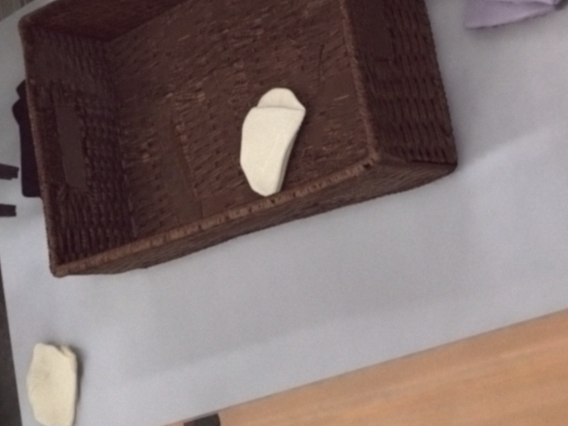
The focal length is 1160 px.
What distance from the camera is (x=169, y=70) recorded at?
118.2cm

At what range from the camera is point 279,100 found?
107.5 cm

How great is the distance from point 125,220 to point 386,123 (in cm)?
37.8

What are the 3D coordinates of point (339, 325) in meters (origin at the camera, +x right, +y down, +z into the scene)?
(0.049, 0.099, 1.031)

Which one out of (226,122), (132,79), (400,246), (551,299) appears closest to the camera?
(551,299)

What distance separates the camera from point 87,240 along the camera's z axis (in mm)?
1133

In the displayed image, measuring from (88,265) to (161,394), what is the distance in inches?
6.67

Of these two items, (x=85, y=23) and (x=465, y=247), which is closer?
(x=465, y=247)

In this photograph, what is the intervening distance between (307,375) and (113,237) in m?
0.251

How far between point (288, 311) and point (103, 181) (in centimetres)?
24.5

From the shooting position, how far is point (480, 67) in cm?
96.1

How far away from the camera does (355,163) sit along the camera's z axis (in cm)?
88.4

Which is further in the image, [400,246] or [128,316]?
[128,316]

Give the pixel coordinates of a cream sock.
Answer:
(260, 136)

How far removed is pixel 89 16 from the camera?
1.159 metres

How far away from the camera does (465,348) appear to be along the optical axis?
3.203 feet

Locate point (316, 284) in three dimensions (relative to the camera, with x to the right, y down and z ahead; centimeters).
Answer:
(2.9, 6.5, 105.0)

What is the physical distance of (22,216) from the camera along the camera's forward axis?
4.318 ft
